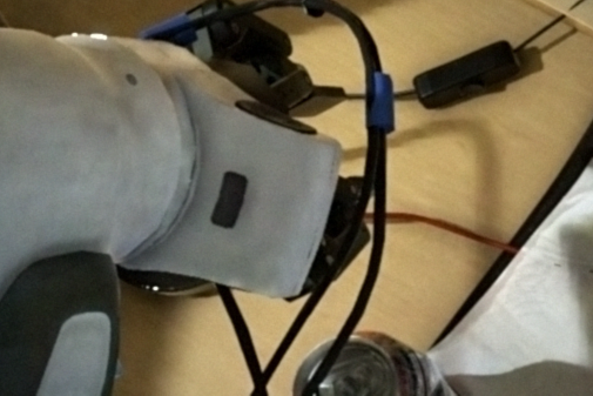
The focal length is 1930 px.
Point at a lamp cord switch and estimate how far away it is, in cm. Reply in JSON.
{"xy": [487, 62], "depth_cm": 105.5}
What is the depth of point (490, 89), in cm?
107.2
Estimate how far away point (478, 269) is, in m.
1.037
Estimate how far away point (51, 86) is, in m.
0.648
